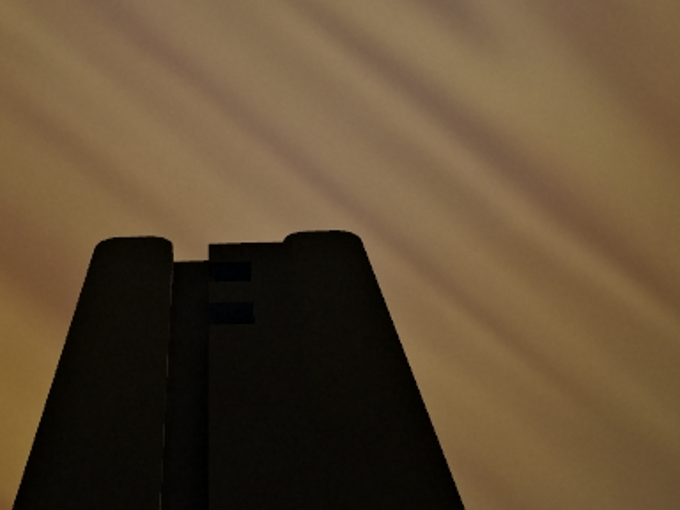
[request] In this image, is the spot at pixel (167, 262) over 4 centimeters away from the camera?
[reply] Yes.
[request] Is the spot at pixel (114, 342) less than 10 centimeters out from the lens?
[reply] Yes.
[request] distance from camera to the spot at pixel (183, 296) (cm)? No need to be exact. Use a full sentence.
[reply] Seen from the camera, the spot at pixel (183, 296) lies at a depth of 6 centimeters.
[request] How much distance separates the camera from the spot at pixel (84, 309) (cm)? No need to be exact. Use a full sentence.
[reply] Measured from the camera, the spot at pixel (84, 309) is 6 centimeters away.
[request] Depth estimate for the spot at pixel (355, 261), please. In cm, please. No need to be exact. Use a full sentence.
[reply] Seen from the camera, the spot at pixel (355, 261) lies at a depth of 6 centimeters.
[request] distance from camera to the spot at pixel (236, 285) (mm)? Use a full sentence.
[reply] From the viewpoint of this photo, the spot at pixel (236, 285) is 62 millimeters away.
